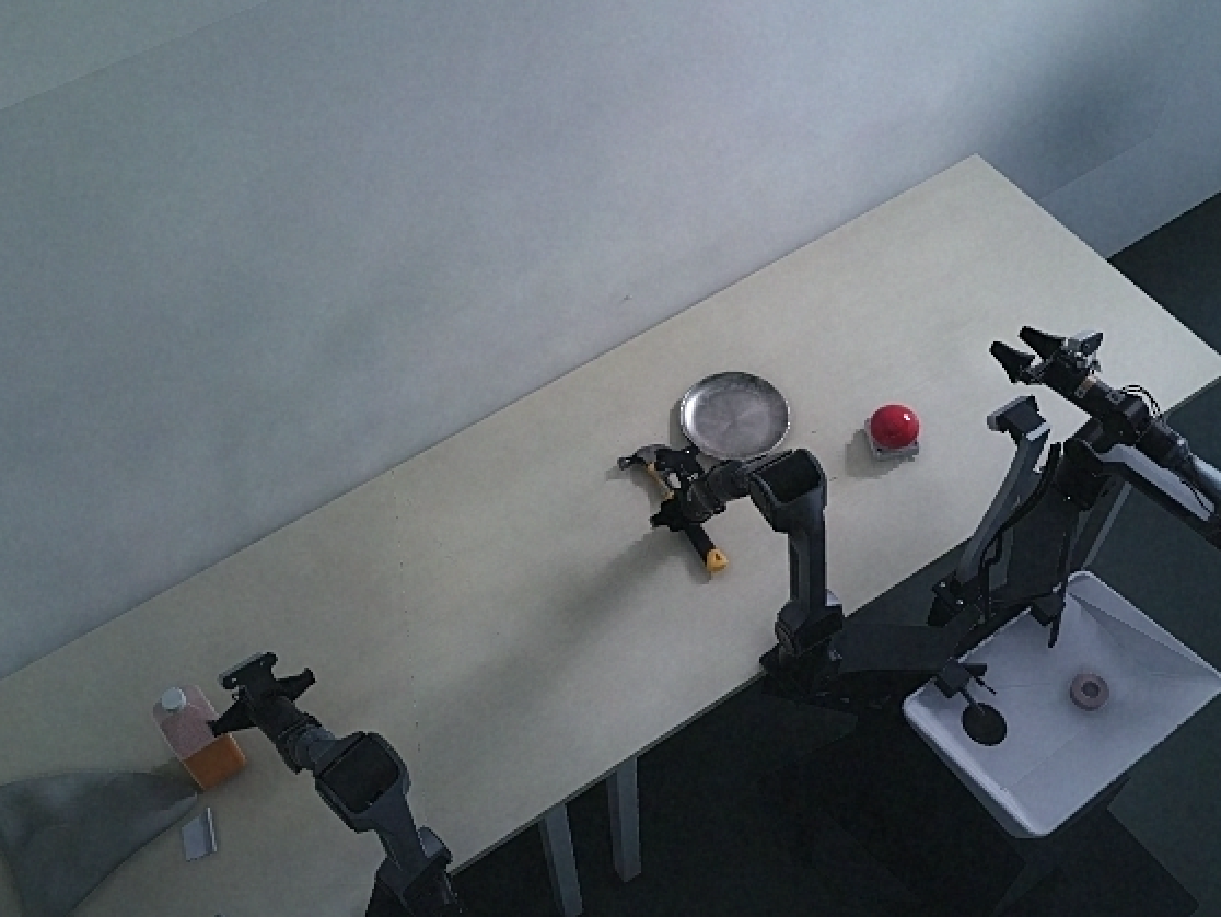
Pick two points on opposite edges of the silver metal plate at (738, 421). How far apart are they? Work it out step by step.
Real size ≈ 20.5 cm
Edge pixels: (678, 416), (789, 416)
Size in the image = 789 - 678 = 111 px
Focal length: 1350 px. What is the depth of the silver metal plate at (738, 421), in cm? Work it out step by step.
Depth = focal length × real size / size in the image = 1350 × 20.5 / 111 = 249.3 cm
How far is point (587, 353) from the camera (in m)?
2.546
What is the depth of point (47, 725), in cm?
216.9
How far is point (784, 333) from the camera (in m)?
2.597
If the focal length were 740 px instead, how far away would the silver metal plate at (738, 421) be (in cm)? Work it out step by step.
Depth = focal length × real size / size in the image = 740 × 20.5 / 111 = 136.7 cm
